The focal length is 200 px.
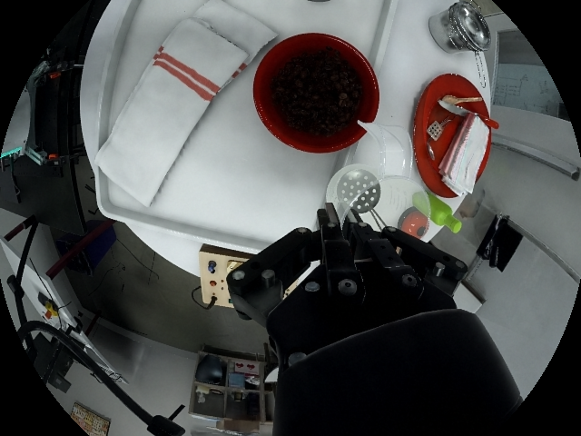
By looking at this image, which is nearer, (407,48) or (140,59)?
(140,59)

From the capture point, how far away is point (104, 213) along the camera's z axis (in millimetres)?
287

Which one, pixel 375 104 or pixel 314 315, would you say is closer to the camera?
pixel 314 315

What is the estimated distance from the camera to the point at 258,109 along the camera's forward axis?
0.219 metres

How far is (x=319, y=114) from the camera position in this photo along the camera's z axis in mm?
273

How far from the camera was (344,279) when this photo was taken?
2.82 inches

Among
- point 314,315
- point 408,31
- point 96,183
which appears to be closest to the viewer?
point 314,315

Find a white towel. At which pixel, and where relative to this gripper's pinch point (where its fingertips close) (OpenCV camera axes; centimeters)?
(160, 101), offset (-23.4, -17.3, 6.3)

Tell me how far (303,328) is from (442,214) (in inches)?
13.22

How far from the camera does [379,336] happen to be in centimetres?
3.5

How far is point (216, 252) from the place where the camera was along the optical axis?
0.352 meters

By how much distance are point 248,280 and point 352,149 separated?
0.853 feet

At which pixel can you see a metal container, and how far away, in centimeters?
(438, 39), 20.0 centimeters

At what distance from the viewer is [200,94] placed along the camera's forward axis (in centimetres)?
23.6

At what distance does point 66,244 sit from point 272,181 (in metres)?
1.447

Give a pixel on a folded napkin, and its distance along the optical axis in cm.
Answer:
[472, 146], 27.2 cm

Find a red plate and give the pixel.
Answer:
(428, 114)

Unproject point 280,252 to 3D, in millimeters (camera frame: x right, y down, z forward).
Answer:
(-5, 17, 101)

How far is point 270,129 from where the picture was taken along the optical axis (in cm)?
23.2

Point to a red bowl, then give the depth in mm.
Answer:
(274, 61), 203 mm

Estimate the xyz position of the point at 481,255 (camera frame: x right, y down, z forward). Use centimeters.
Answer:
(90.1, 17.8, 65.3)

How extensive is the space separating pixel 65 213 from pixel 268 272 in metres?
0.603
